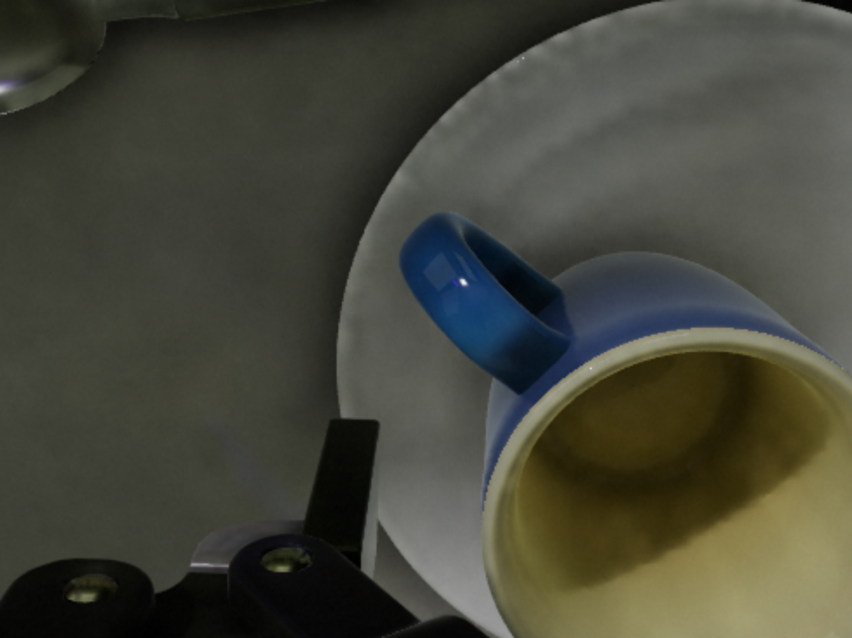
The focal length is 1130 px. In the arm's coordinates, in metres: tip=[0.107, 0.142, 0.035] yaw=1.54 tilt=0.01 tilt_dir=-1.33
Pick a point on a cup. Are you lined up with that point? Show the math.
Cup: pixel (715, 477)
Spot straight below the gripper: (611, 361)
Error right in the image ≈ 0.021 m
Error up in the image ≈ -0.020 m
Image right, in the arm's axes = (cos(yaw), sin(yaw)) = (cos(1.54), sin(1.54)) = (0.031, 1.000)
Image up, in the arm's axes = (-sin(yaw), cos(yaw)) = (-1.000, 0.031)
Move = error right × image right + error up × image up = 0.021 × (0.031, 1.000) + (-0.020) × (-1.000, 0.031) = (0.021, 0.020) m
New position = tip + move = (0.107, 0.142) + (0.021, 0.020) = (0.128, 0.162) m
Length of the move = √(0.021² + 0.020²) = 0.029 m
Lined up (within 0.02 m)? 0.029 ≥ 0.02, so no
